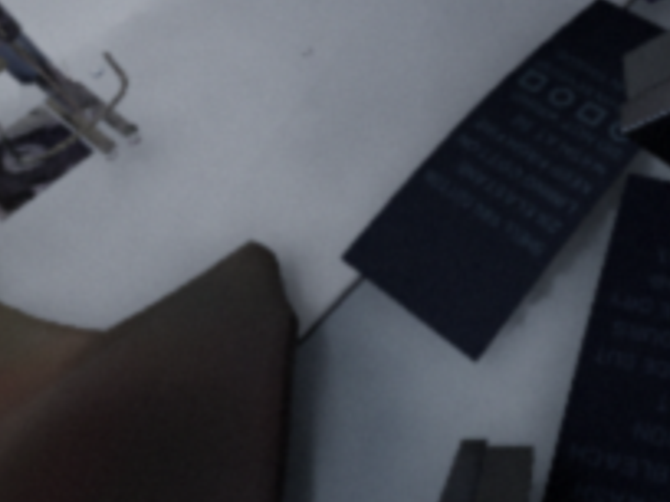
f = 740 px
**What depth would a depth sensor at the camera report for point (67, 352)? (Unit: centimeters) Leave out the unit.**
18.7

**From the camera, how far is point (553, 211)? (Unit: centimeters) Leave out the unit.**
15.8

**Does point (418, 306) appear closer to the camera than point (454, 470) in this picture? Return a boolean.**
False

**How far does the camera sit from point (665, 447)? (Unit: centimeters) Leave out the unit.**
12.4

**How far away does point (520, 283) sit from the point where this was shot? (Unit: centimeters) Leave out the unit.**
15.5

